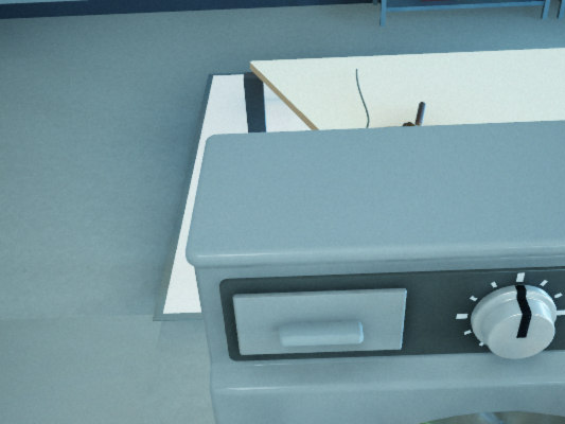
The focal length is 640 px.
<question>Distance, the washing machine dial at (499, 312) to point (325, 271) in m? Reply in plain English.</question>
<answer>Point (325, 271) lies at a distance from the washing machine dial at (499, 312) of about 0.103 metres.</answer>
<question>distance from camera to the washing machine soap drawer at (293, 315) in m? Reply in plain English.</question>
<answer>Measured from the camera, the washing machine soap drawer at (293, 315) is 0.383 metres away.</answer>
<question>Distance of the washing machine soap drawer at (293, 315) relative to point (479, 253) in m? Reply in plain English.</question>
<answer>distance from point (479, 253) to the washing machine soap drawer at (293, 315) is roughly 0.114 metres</answer>
